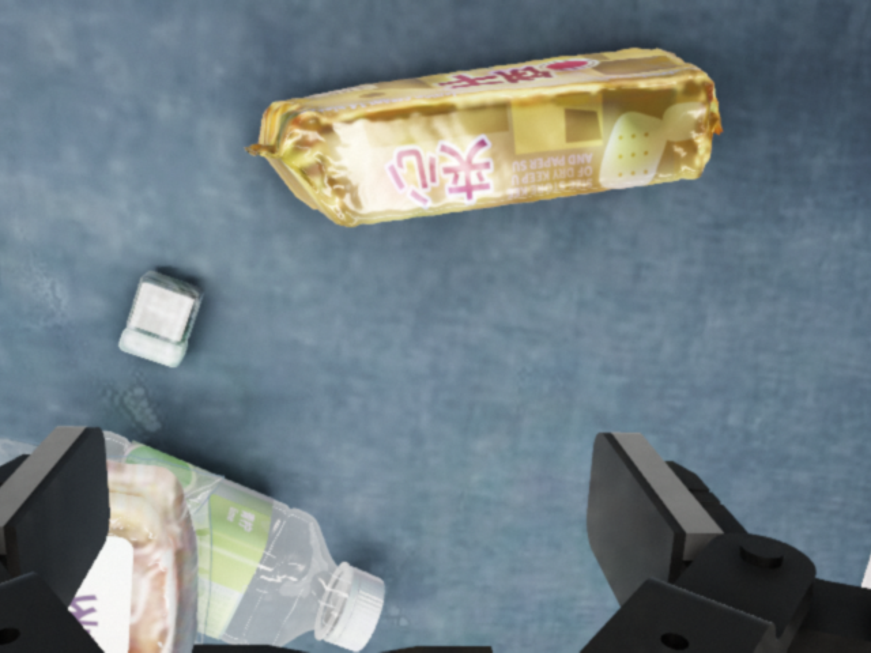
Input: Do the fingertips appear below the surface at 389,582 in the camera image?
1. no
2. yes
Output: 1
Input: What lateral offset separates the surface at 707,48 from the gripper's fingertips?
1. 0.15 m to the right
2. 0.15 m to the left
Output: 1
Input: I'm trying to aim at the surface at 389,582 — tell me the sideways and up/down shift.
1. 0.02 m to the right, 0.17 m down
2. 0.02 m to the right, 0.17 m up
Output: 1
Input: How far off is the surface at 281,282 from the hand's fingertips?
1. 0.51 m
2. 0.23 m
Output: 2
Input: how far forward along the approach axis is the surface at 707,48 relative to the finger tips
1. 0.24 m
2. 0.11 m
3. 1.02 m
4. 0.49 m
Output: 1
